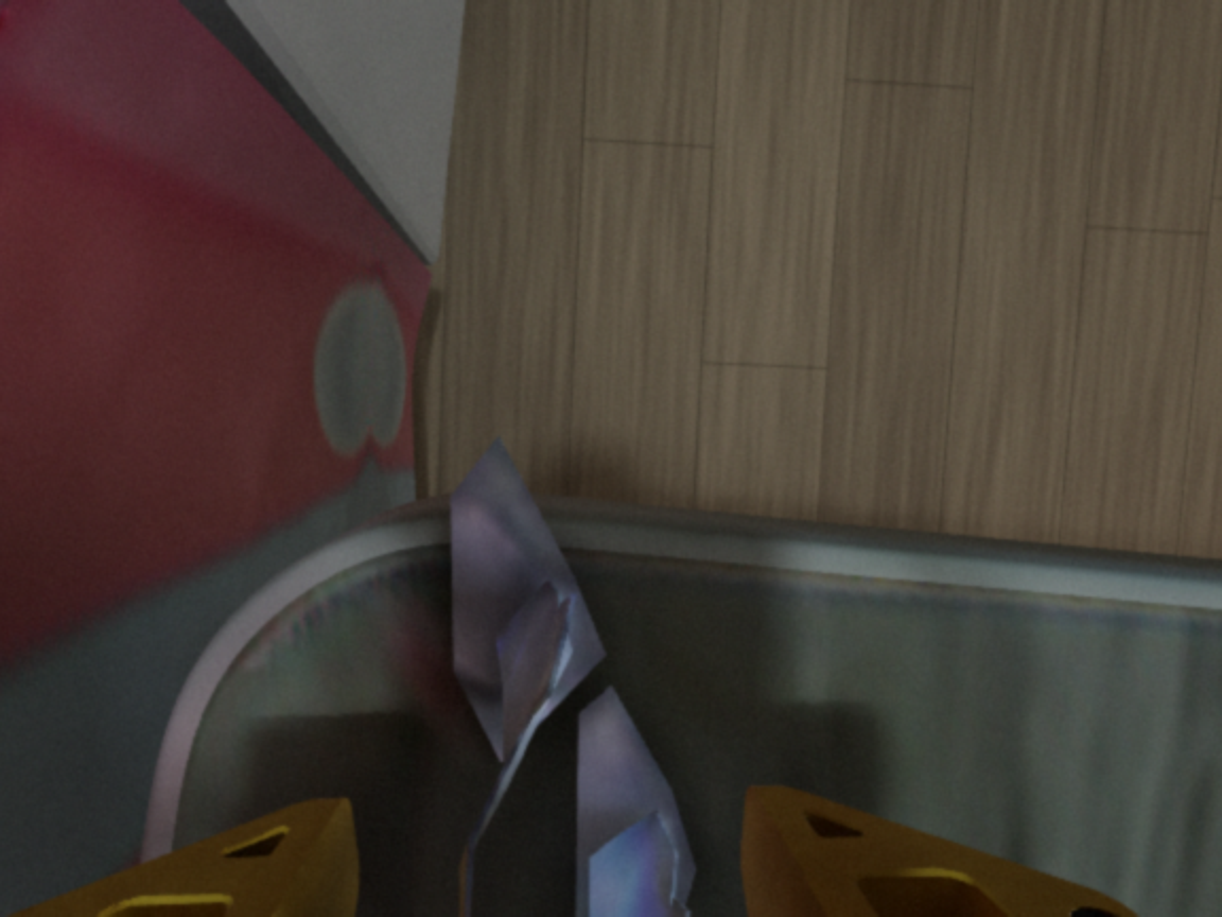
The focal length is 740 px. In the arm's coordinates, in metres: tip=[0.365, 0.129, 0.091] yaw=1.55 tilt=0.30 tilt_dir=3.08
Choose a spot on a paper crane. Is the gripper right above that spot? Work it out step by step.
Paper crane: at (618, 775)
Where the gripper would land: (549, 707)
Error right in the picture ≈ 0.012 m
Error up in the picture ≈ -0.012 m
Picture right, in the arm's axes = (cos(yaw), sin(yaw)) = (cos(1.55), sin(1.55)) = (0.021, 1.000)
Picture up, in the arm's axes = (-sin(yaw), cos(yaw)) = (-1.000, 0.021)
Move = error right * picture right + error up * picture up = 0.012 * (0.021, 1.000) + (-0.012) * (-1.000, 0.021) = (0.012, 0.012) m
Goal = tip + move = (0.365, 0.129) + (0.012, 0.012) = (0.377, 0.141) m
Length of the move = sqrt(0.012^2 + 0.012^2) = 0.017 m
Lined up (within 0.02 m)? 0.017 < 0.02, so yes
